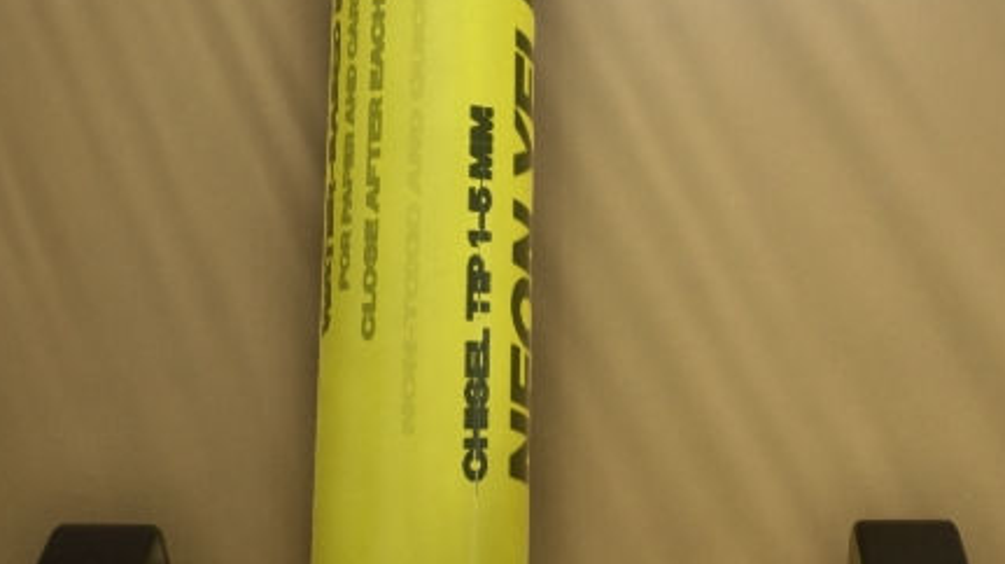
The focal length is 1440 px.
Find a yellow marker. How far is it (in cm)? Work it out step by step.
Location: (434, 31)
Edges: (329, 134), (533, 137)
Span in pixels = √((533 - 329)² + (137 - 134)²) = 204 px
Physical span ≈ 1.6 cm
Distance = focal length × physical span / span in pixels = 1440 × 1.6 / 204 = 11.3 cm
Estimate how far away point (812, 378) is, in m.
0.127
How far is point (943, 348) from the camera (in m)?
0.128
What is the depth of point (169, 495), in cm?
12.3
